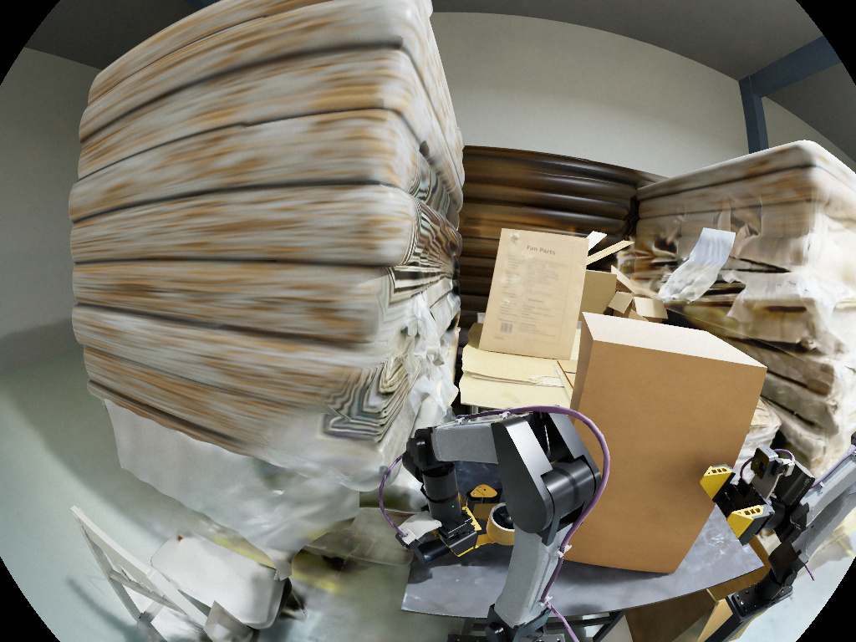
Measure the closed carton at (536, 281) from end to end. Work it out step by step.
Actual size ≈ 52.0 cm
Edges: (524, 356), (545, 233)
Size in pixels = √((545 − 524)² + (356 − 233)²) = 125 px
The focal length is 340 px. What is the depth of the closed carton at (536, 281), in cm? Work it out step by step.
Distance = focal length × actual size ÷ size in pixels = 340 × 52.0 ÷ 125 = 141.4 cm
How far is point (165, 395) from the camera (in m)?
0.727
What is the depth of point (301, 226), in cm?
56.9
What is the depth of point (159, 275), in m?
0.657
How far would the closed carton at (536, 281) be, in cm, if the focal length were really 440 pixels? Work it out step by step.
Distance = focal length × actual size ÷ size in pixels = 440 × 52.0 ÷ 125 = 183.0 cm
